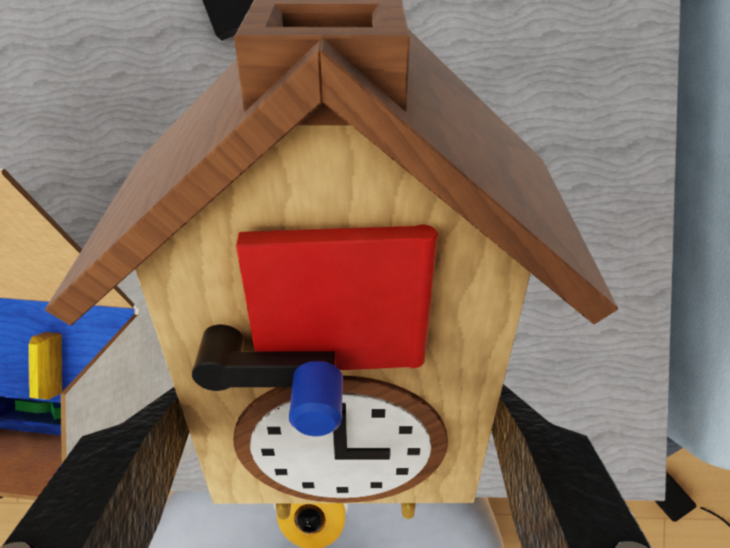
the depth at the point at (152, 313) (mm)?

About 106 mm.

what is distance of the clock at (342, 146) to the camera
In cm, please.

About 8.4 cm.

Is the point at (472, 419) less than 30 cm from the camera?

Yes.

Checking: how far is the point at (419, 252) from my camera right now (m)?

About 0.091 m.

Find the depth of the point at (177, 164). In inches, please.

About 3.5 in.

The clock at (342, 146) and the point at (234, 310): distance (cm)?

About 4.0 cm.

